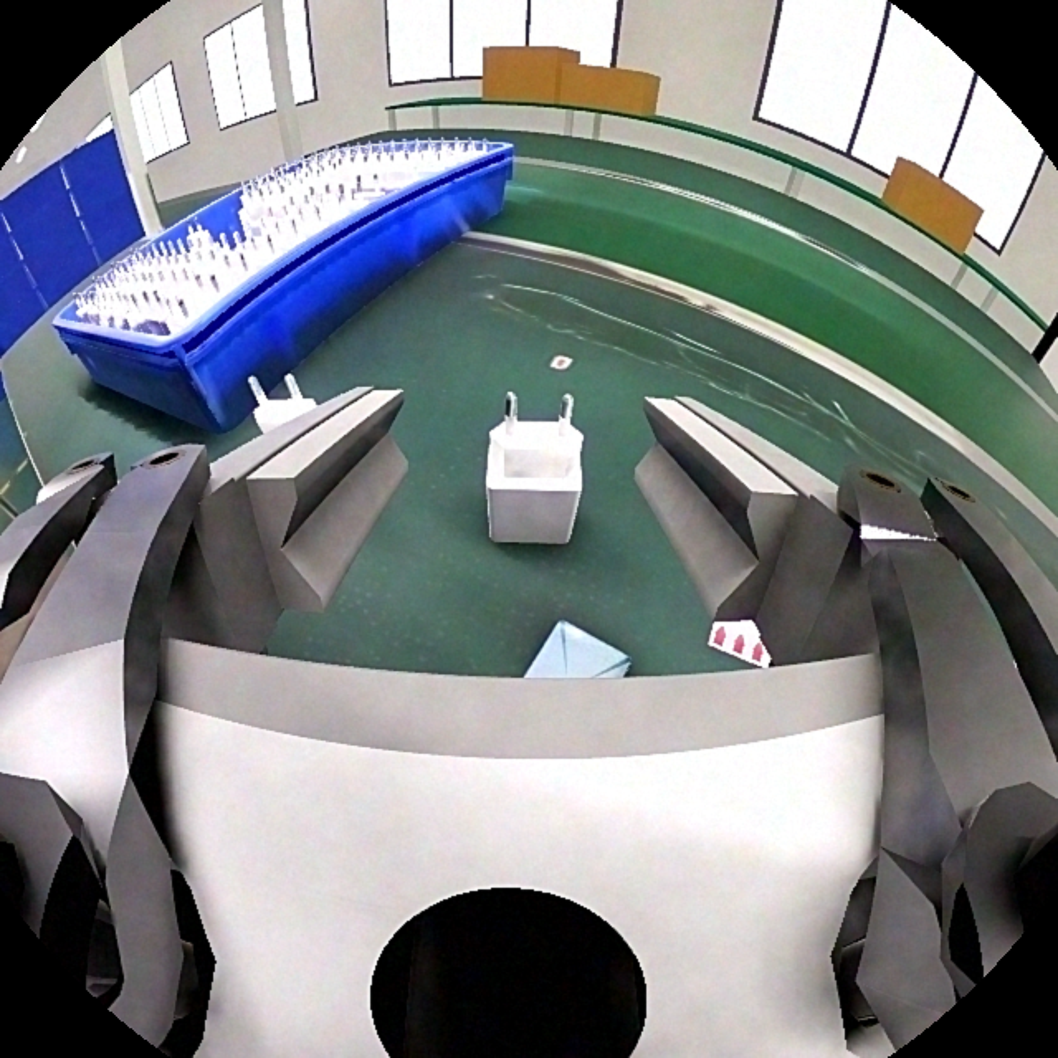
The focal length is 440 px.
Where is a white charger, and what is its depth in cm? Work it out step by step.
Pixel: (534, 506)
Opposite edges: (488, 466), (580, 469)
Apparent size = √((580 − 488)² + (469 − 466)²) = 92 px
True size ≈ 3.7 cm
Distance = focal length × true size / apparent size = 440 × 3.7 / 92 = 17.7 cm
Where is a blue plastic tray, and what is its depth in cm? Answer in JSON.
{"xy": [116, 338], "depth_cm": 17.5}
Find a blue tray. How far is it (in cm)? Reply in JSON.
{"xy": [321, 291], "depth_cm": 25.7}
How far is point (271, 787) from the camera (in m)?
0.015
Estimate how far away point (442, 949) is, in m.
0.013
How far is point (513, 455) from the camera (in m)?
0.160
